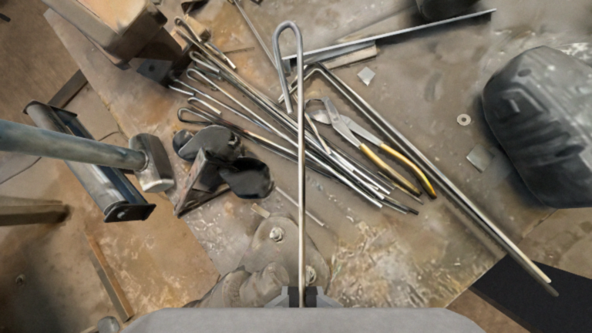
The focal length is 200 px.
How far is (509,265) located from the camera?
551 mm

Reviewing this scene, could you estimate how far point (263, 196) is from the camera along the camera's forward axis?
32.9cm

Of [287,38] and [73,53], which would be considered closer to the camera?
[287,38]

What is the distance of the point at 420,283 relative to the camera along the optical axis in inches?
11.13

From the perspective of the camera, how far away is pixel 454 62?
0.317 metres

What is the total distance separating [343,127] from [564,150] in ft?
0.780

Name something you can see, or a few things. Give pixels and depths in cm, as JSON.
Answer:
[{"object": "sledge hammer", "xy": [140, 160], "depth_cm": 33.5}, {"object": "long metal rod", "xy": [302, 213], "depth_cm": 17.2}, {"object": "yellow handled pliers", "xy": [331, 118], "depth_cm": 33.2}, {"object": "triangular metal bracket", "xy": [186, 195], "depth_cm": 32.3}]

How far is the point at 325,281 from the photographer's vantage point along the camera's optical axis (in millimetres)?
289

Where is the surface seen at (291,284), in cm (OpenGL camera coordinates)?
(-0.6, -17.3, -29.7)

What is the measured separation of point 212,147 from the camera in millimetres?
300

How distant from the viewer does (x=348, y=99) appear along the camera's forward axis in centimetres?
33.1

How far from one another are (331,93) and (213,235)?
320mm

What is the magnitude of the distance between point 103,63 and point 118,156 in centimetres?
33.1

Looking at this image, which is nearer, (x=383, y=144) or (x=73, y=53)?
(x=383, y=144)

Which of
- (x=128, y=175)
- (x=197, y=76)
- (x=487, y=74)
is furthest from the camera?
(x=128, y=175)

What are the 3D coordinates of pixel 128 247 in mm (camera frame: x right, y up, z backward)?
(-1174, -569, -1411)

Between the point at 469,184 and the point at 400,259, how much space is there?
0.477 ft

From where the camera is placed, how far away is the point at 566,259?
95.2cm
